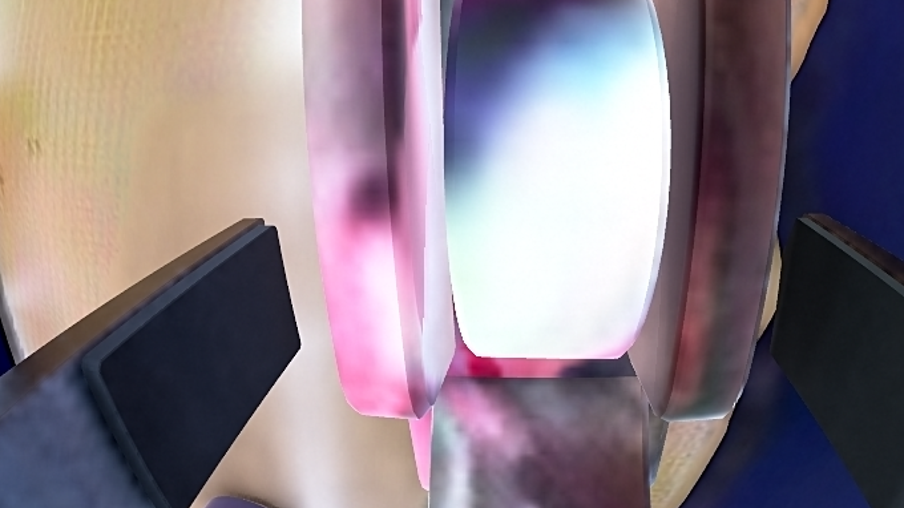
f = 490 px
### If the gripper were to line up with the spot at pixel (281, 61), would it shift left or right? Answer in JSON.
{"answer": "left"}

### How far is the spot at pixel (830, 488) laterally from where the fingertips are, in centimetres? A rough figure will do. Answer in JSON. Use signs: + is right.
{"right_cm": 11}

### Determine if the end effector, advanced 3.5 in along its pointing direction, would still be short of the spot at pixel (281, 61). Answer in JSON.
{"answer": false}

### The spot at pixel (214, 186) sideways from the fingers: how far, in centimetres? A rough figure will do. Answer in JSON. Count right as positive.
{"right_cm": -8}

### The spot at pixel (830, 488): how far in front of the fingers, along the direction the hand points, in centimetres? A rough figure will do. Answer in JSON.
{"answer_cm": 4}

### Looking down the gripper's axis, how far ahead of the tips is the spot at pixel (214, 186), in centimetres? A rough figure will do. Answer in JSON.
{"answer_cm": 4}

